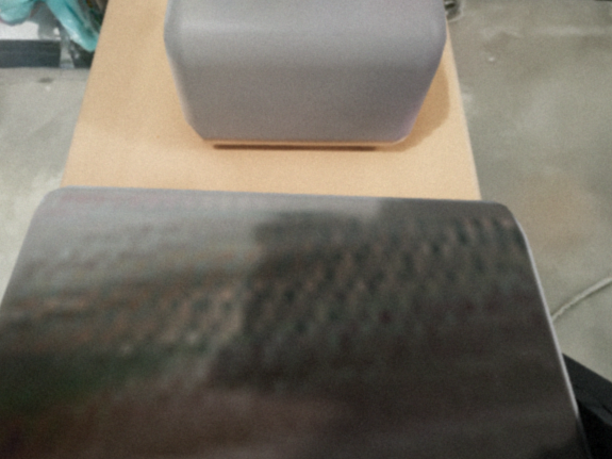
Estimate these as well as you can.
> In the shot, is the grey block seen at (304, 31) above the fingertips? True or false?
True
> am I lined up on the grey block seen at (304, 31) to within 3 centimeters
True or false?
False
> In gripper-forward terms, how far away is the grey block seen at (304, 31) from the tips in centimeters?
Around 4.1 centimeters
